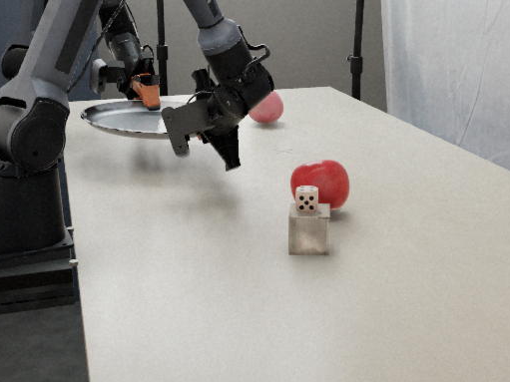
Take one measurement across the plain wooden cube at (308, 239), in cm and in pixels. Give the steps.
Actual size ≈ 5.1 cm
Edge pixels: (308, 213), (308, 255)
Size in pixels = 255 - 213 = 42 px
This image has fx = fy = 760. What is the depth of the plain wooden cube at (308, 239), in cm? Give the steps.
Distance from the camera = focal length · actual size / size in pixels = 760 · 5.1 / 42 = 92.3 cm
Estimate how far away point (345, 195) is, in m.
1.01
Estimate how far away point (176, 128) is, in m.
1.10
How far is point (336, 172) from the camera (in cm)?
100.1
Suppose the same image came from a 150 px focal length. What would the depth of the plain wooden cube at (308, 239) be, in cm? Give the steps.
Distance from the camera = focal length · actual size / size in pixels = 150 · 5.1 / 42 = 18.2 cm
